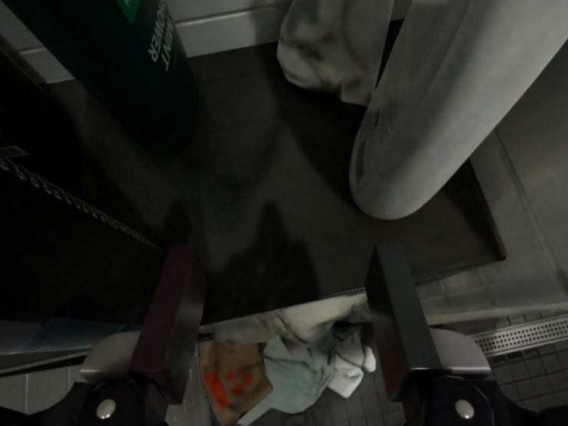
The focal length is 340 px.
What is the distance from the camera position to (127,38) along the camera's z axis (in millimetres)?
156

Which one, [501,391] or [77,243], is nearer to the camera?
[501,391]

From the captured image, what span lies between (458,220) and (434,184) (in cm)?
9.9

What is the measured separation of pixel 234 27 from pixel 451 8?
205 millimetres

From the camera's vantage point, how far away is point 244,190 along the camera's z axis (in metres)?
0.238

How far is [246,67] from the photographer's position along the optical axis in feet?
0.893

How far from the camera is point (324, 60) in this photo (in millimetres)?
250

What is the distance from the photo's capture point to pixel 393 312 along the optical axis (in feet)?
0.267

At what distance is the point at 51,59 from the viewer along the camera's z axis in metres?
0.256

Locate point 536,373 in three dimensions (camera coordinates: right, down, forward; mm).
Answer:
(760, 484, 1015)

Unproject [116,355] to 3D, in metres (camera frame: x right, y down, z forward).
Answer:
(-0.038, 0.032, 0.077)

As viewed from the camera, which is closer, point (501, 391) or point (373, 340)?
point (501, 391)

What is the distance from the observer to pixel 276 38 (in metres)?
0.277

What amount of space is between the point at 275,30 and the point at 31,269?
0.790ft

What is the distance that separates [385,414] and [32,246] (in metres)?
1.136

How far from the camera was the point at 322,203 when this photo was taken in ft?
0.764

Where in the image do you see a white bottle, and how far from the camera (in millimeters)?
(444, 59), 96 millimeters

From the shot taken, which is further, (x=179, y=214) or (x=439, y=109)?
(x=179, y=214)
